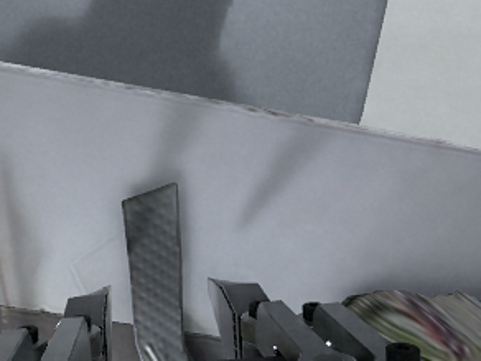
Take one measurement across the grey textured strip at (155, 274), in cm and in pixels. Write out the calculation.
Actual span ≈ 1.9 cm
Edges: (130, 277), (182, 272)
Apparent span = sqrt((182 - 130)^2 + (277 - 272)^2) = 52 px
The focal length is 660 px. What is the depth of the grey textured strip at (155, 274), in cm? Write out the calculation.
Depth = focal length * actual span / apparent span = 660 * 1.9 / 52 = 24.1 cm
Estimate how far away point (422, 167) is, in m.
0.246
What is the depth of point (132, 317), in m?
0.243
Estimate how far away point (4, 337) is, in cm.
14.3
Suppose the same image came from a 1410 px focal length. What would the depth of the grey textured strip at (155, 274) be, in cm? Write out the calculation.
Depth = focal length * actual span / apparent span = 1410 * 1.9 / 52 = 51.5 cm
